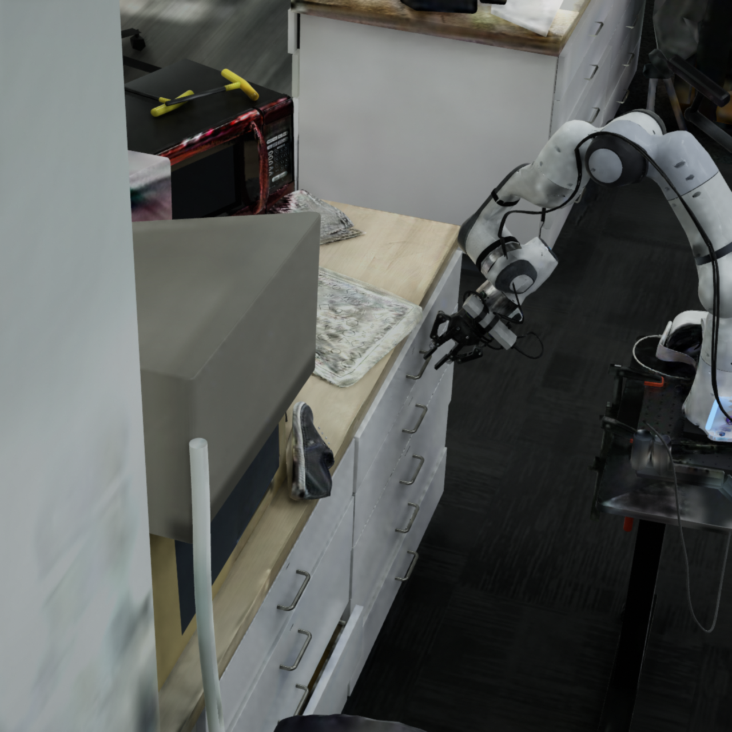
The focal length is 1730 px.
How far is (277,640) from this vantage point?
10.220 feet

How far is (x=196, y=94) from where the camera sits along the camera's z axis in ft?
12.47

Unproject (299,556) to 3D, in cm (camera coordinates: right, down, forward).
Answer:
(-12.1, 34.7, 316.0)

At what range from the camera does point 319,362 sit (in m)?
3.50

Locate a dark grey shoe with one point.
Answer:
(304, 455)

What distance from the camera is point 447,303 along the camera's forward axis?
3.95 metres

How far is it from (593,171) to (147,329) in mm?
1112

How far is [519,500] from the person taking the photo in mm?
4535

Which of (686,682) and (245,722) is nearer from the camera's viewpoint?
(245,722)

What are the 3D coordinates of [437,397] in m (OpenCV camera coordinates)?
(0.169, 0.073, 4.065)

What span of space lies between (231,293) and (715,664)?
1.99 metres

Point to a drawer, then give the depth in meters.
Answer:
(400, 476), 3.839 meters

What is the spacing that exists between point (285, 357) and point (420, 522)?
149.5 centimetres

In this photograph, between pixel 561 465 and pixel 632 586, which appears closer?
pixel 632 586

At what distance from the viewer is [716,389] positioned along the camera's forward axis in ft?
10.76

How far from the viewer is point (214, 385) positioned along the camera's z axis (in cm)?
246.3

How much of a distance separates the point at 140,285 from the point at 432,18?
2632mm

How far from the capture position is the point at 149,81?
392.2 cm

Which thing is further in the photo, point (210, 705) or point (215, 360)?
point (210, 705)
